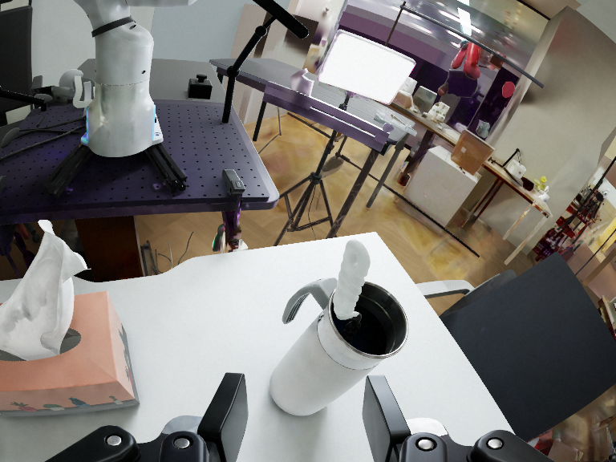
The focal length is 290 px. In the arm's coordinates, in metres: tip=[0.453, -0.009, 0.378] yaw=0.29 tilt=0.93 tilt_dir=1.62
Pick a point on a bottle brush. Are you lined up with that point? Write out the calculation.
Bottle brush: pixel (346, 296)
Spot straight below the gripper: (234, 444)
Offset right in the picture: about 0.041 m
Offset up in the picture: about 0.083 m
Picture right, in the arm's axes = (cos(yaw), sin(yaw)) = (cos(0.29), sin(0.29)) = (0.958, 0.286)
Picture up, in the arm's axes = (-sin(yaw), cos(yaw)) = (-0.286, 0.958)
Move = offset right * picture right + offset up * picture up = 0.041 * (0.958, 0.286) + 0.083 * (-0.286, 0.958) = (0.016, 0.091) m
Target = tip + move = (0.453, -0.009) + (0.016, 0.091) = (0.469, 0.082) m
Length of the move = sqrt(0.016^2 + 0.091^2) = 0.092 m
Lined up (within 0.02 m)? 0.092 >= 0.02, so no
